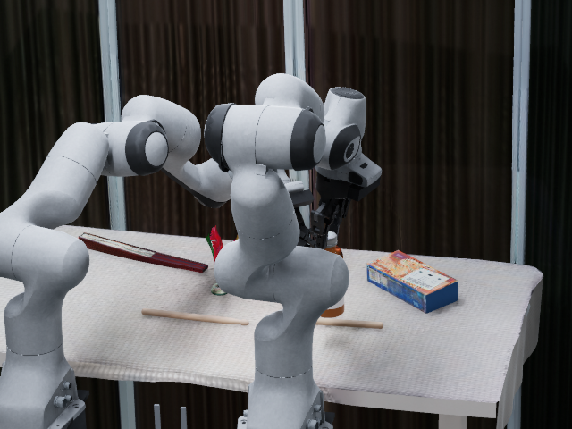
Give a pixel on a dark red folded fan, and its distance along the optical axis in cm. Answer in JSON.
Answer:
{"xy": [105, 243], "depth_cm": 492.4}

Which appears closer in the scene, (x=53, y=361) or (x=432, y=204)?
(x=53, y=361)

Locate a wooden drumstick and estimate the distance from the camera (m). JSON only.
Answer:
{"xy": [357, 324], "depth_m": 4.575}

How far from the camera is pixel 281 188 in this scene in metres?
3.843

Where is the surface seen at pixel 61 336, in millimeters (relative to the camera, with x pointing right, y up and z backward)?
(-438, -238, -4242)

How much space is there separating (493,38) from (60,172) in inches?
46.05

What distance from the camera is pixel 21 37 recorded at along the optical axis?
16.180 ft

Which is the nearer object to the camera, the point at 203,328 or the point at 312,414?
the point at 312,414

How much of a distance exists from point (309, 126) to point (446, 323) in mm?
921

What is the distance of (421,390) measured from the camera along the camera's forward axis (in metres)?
4.334

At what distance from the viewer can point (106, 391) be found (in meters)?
5.373

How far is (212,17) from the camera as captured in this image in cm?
491.5

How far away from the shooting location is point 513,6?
4.849 m

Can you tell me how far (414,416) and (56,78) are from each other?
3.929ft

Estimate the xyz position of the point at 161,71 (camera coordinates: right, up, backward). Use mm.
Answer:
(-287, 330, -5015)

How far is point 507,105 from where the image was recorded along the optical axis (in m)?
4.946

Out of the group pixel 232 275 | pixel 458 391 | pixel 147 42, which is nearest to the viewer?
pixel 232 275

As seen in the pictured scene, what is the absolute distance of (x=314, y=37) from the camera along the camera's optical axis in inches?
190.76

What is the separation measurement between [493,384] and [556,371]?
71.7 centimetres
